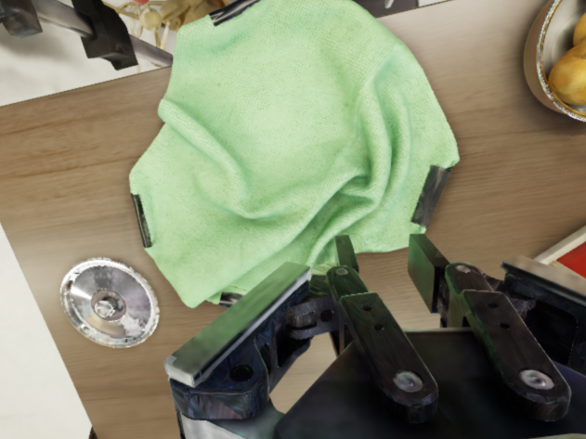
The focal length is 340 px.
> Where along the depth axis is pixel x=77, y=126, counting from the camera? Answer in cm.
Looks like 27.9 centimeters.
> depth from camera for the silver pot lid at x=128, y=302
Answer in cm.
About 32.1 centimeters from the camera.
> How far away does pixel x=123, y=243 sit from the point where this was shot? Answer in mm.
Looks like 307 millimeters.
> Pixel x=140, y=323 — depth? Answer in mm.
Close to 330 millimeters.
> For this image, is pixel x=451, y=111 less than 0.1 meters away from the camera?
No.
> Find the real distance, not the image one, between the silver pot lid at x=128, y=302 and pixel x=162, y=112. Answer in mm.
roughly 187 millimeters
